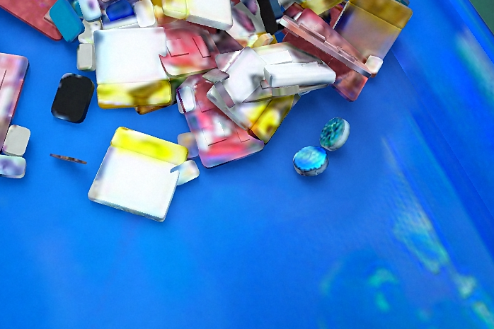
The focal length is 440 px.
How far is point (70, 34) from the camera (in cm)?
11.5
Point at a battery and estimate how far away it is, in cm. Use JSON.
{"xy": [134, 181], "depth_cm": 10.4}
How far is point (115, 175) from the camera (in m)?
0.104
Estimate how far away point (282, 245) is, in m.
0.109
